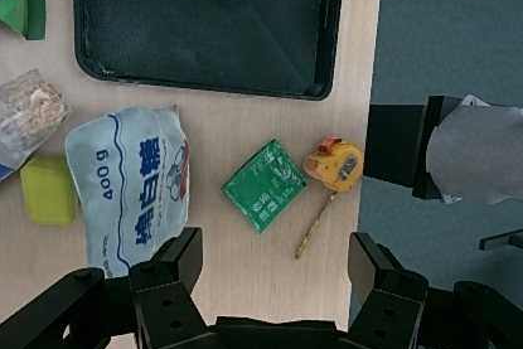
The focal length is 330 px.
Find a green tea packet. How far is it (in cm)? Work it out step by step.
Pixel: (267, 171)
Edges: (240, 210), (291, 160)
Apparent span = sqrt((291 - 240)^2 + (210 - 160)^2) = 71 px
Real span: about 9.5 cm
Depth = focal length * real span / apparent span = 330 * 9.5 / 71 = 44.2 cm
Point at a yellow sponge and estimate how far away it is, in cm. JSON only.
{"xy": [56, 192], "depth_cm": 26.6}
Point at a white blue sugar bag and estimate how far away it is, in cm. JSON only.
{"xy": [151, 145], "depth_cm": 24.6}
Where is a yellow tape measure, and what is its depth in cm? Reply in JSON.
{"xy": [332, 161], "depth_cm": 42.7}
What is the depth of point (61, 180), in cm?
26.7
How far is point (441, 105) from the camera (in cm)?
51.7
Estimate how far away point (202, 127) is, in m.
0.379
